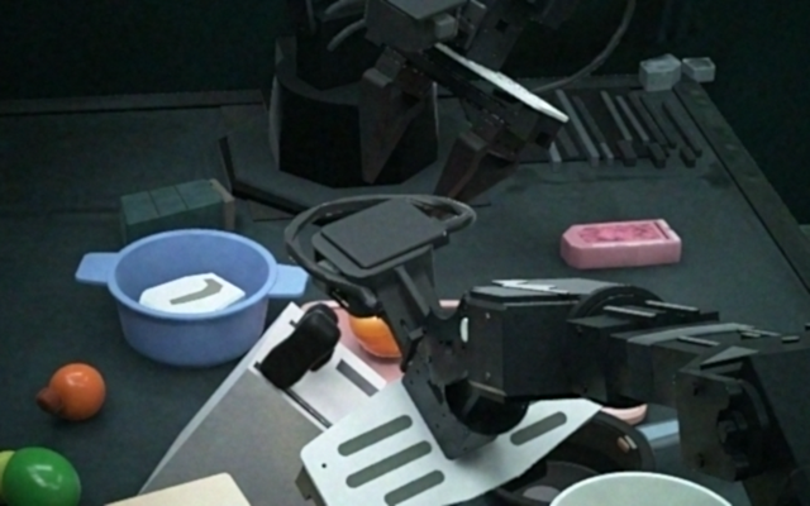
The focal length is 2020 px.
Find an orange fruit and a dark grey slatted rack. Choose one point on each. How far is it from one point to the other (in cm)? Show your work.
Orange fruit: at (74, 383), depth ≈ 125.4 cm
Dark grey slatted rack: at (663, 138), depth ≈ 164.1 cm
Offset in the image plane ≈ 45.1 cm
Depth offset = 164.1 - 125.4 = 38.7 cm
Total distance = √(offset in the image plane² + depth offset²) = √(45.1² + 38.7²) = 59.4 cm
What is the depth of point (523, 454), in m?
0.938
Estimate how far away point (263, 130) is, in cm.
162.4
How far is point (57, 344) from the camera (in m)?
1.351
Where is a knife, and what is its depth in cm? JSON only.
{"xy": [292, 351], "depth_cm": 111.5}
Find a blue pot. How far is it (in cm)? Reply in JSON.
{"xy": [187, 332], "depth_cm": 130.5}
